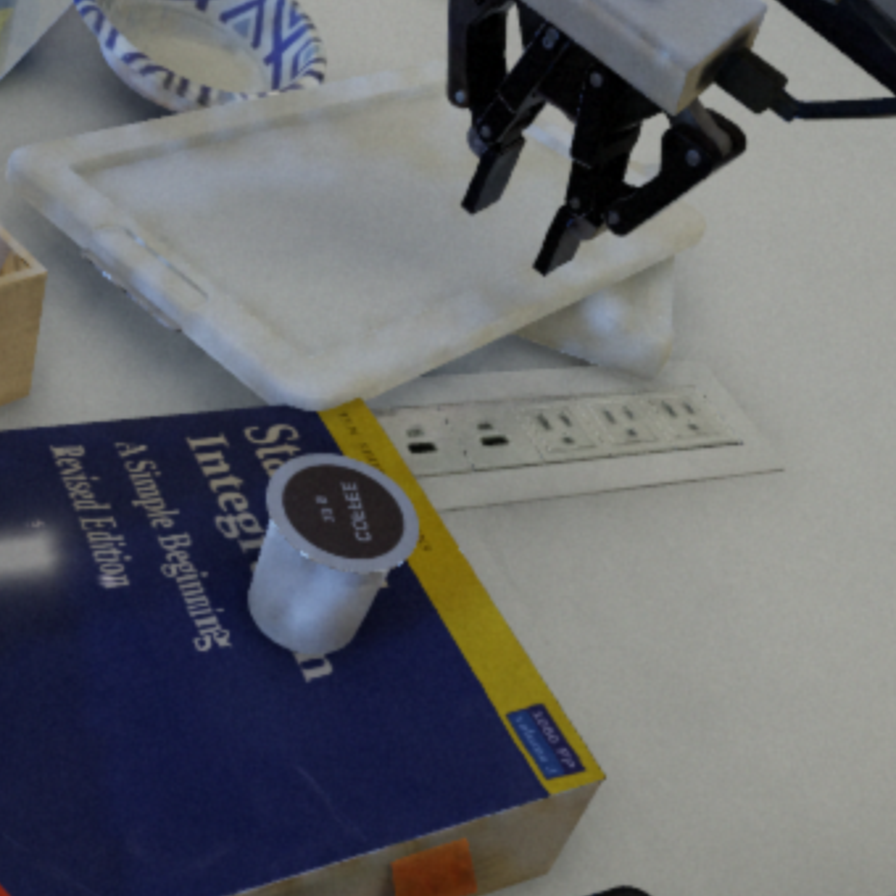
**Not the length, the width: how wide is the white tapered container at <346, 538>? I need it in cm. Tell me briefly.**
Probably around 4.1 cm.

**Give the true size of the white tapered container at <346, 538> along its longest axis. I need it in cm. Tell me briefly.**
close to 6.1 cm

